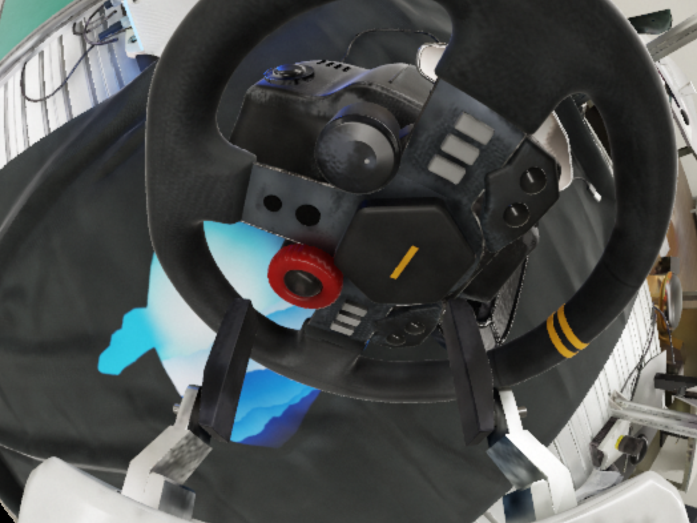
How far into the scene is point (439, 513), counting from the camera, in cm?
30.4 cm, roughly.

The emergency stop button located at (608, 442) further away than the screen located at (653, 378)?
no

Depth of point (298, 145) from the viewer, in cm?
Around 18.5 cm.

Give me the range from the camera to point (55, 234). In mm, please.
Point (55, 234) sits about 227 mm away.

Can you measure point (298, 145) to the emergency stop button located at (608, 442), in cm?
About 67.6 cm apart.

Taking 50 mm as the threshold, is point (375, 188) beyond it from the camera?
yes

